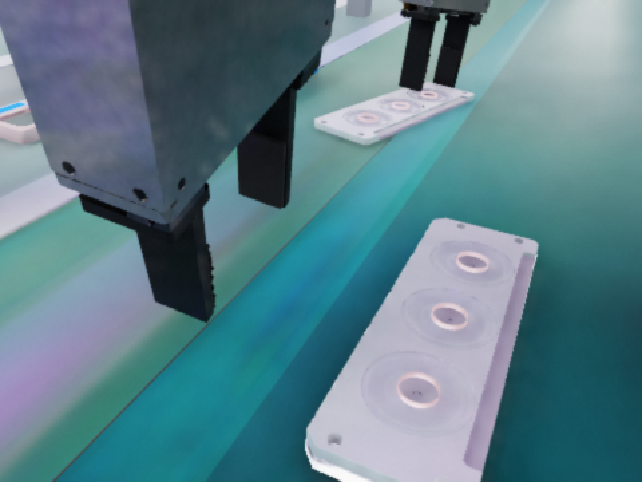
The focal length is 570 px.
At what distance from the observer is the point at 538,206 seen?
0.473m

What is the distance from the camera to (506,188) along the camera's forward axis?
0.501 metres

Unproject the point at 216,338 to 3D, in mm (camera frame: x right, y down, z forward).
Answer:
(-57, 53, 312)

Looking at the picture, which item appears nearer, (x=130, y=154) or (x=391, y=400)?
(x=130, y=154)

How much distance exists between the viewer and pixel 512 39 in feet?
3.404

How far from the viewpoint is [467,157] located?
55.5cm

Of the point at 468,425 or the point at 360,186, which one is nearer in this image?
the point at 468,425

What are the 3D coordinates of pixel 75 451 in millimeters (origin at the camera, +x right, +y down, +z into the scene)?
(-106, 91, 247)

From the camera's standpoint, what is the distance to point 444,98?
692 mm

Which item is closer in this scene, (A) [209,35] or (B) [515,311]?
(A) [209,35]

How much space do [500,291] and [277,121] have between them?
0.169 m

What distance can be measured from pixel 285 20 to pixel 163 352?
0.180m

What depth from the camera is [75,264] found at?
0.365 meters

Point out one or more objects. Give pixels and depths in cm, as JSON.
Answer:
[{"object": "rectangular plate", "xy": [438, 402], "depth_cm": 26.6}]

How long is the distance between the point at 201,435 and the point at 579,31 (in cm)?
118.3

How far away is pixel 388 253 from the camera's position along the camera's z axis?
39.7cm

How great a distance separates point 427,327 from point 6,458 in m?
0.210

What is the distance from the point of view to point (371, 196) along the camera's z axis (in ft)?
1.536
